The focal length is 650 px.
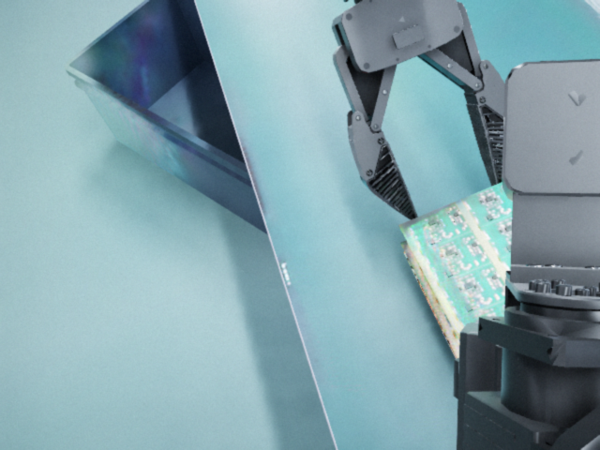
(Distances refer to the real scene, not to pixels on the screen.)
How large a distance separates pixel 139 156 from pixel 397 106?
130.7cm

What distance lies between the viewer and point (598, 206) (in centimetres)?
21.3

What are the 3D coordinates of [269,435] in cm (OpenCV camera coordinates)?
(-5.9, 40.6, 125.4)

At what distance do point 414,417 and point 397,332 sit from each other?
0.068 m

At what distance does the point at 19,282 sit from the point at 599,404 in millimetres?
1697

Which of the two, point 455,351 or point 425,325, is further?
point 425,325

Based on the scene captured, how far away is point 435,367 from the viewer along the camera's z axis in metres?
0.478

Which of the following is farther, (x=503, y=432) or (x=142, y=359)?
(x=142, y=359)

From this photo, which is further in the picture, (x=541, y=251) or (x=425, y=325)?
(x=425, y=325)

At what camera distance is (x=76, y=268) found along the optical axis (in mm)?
1634

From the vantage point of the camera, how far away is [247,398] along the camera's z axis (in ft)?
4.302

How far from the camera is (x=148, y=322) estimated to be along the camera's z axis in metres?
1.483

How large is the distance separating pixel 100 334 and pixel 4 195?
64.0 centimetres

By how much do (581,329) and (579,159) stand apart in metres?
0.082

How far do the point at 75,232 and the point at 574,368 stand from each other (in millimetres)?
1691

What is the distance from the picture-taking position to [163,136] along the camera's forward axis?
1.510m

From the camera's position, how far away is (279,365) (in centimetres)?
133.8

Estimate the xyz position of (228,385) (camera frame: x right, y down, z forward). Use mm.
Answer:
(-148, 331, 1339)

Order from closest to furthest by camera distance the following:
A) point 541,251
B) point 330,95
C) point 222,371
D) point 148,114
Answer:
point 541,251, point 330,95, point 222,371, point 148,114

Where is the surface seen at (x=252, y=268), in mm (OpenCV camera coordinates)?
(-109, 101, 1502)

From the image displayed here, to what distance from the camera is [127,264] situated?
5.250 ft

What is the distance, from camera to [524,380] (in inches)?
6.42

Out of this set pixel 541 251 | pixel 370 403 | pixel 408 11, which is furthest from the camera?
pixel 370 403
